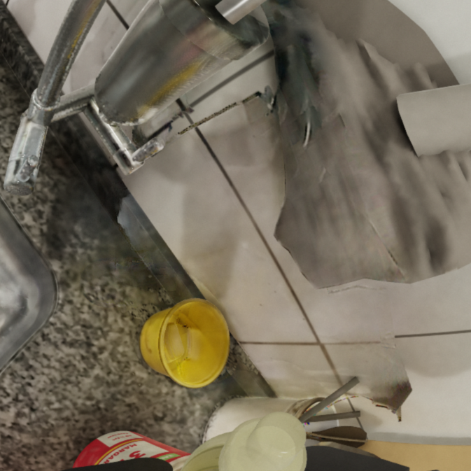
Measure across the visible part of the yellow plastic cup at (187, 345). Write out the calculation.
Physical span ~ 12.8 cm
Edge pixels: (147, 365), (228, 327)
Apparent span = sqrt((228 - 147)**2 + (365 - 327)**2) = 89 px
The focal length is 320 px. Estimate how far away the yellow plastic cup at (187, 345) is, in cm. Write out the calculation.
Depth = focal length * physical span / apparent span = 320 * 12.8 / 89 = 46.0 cm
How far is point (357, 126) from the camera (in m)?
0.189
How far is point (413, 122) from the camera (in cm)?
14.9
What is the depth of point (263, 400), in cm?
49.7
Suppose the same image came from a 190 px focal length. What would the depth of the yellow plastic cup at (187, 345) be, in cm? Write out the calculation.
Depth = focal length * physical span / apparent span = 190 * 12.8 / 89 = 27.3 cm
